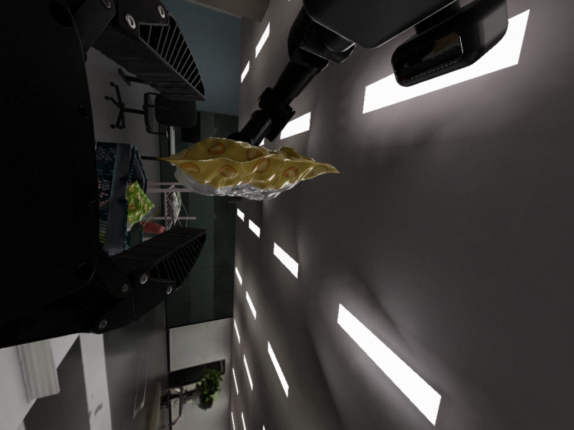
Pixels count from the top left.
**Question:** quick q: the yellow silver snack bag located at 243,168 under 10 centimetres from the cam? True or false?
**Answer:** false

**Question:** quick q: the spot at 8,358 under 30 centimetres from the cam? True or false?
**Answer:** false

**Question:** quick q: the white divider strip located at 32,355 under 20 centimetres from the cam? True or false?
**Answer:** false

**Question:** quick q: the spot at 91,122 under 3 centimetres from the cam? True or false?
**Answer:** false

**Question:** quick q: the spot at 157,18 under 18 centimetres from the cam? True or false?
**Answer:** true

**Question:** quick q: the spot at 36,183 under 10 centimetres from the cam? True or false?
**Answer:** true

